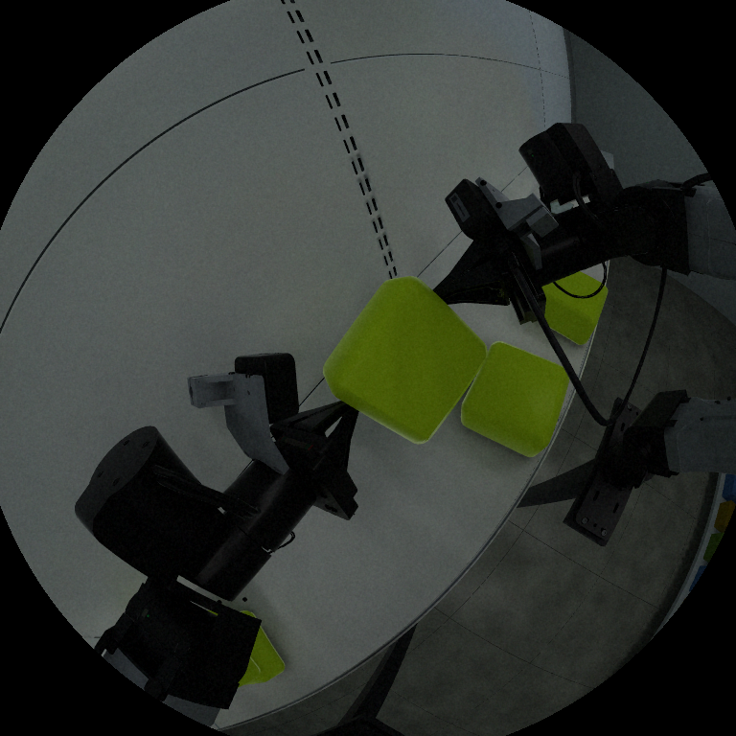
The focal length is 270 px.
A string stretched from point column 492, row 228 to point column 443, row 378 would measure 13.9 centimetres.
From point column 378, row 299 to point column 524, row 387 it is 21.6 centimetres.
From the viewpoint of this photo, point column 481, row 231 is 14.8 centimetres away.
